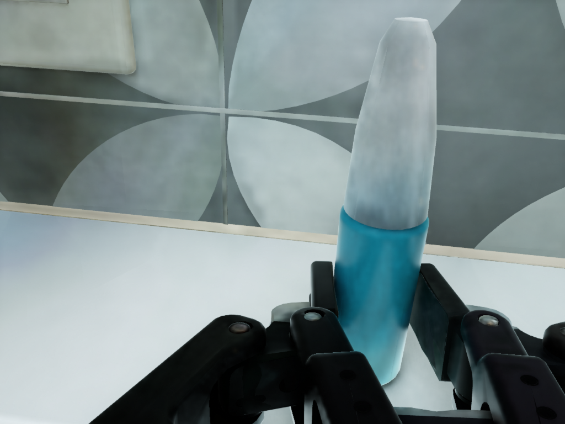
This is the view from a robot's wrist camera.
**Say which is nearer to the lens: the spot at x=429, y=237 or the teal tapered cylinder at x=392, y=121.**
That's the teal tapered cylinder at x=392, y=121.

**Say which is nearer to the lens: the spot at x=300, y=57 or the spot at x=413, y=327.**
That's the spot at x=413, y=327.

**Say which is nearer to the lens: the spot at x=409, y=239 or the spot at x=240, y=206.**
That's the spot at x=409, y=239.

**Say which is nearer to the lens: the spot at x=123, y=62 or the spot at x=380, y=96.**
That's the spot at x=380, y=96.

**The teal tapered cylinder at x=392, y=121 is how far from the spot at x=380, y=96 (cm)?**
approx 0.7 centimetres

